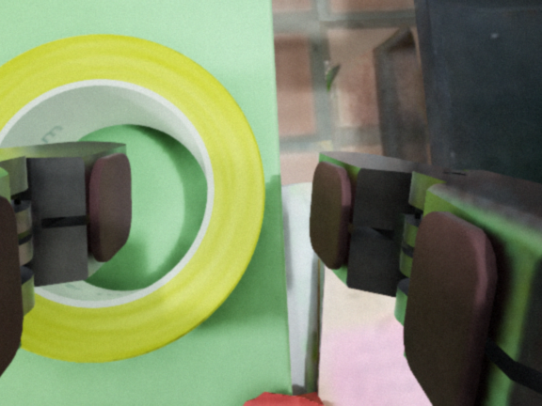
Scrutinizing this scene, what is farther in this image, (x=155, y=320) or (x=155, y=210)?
(x=155, y=210)

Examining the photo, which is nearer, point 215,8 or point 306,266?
point 215,8

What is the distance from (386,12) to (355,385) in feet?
3.112

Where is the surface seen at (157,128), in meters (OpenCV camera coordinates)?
(-0.050, -0.033, 0.185)

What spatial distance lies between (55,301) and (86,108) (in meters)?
0.073

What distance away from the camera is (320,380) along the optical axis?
20.8cm

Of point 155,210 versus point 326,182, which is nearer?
point 326,182

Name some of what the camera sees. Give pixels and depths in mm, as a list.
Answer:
- yellow tape roll (183, 93): 147 mm

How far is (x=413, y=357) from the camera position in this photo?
78 millimetres

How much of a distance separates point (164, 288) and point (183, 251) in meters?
0.045

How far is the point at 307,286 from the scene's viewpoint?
23.0cm

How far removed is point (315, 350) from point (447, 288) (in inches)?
6.76

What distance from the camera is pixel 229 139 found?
0.481 feet

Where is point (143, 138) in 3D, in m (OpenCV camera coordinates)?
(-0.057, -0.029, 0.187)

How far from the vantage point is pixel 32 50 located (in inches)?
5.61

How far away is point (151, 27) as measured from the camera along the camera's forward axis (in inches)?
7.63

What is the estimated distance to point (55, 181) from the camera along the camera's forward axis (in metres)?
0.102

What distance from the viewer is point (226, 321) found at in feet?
0.593
